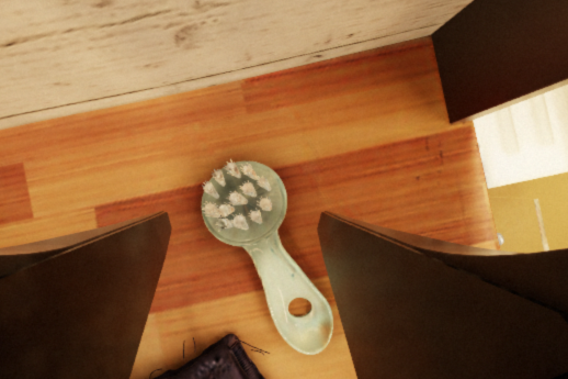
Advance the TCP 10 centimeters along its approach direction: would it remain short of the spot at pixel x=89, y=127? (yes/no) no
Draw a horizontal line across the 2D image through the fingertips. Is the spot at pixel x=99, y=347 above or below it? The spot at pixel x=99, y=347 appears below the fingertips in the 2D image.
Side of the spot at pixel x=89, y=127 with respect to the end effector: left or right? Easy: left.
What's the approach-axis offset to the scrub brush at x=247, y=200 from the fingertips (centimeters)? About 1.4 centimeters.
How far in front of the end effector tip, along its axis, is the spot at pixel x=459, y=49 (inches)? That'd be 2.4 inches.
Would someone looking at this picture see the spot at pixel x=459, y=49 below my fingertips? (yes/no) No.
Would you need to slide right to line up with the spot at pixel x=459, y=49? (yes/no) yes
